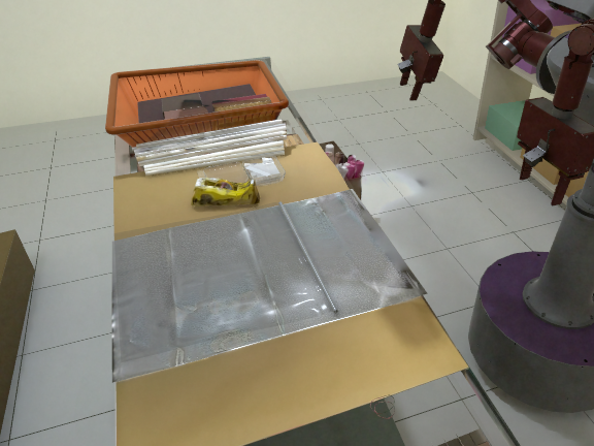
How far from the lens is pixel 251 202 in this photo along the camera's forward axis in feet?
4.577

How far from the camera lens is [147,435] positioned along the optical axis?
2.868 feet

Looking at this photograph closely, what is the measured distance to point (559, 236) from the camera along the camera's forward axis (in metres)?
1.601

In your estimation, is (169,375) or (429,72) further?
(429,72)

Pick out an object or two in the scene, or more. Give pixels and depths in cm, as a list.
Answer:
- large silver-grey plastic sheet (339,218): 132.8 cm
- long whitish tube (270,123): 159.3 cm

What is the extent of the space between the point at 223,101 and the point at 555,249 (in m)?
1.178

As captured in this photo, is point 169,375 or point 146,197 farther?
point 146,197

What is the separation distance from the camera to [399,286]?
112.0 centimetres

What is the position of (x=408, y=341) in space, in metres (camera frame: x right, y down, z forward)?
(0.221, 0.233, 1.000)

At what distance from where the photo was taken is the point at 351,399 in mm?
905

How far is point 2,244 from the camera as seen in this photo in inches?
90.44

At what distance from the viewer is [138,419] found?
0.898 metres

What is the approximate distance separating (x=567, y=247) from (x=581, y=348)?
0.339m

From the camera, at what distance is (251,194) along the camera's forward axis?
1384 mm

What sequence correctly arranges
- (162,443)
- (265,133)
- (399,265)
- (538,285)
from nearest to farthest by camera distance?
(162,443) → (399,265) → (265,133) → (538,285)

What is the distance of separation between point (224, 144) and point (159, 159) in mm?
194

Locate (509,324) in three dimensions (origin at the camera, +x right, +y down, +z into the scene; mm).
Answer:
(725, 346, 1707)

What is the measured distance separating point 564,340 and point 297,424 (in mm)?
1171
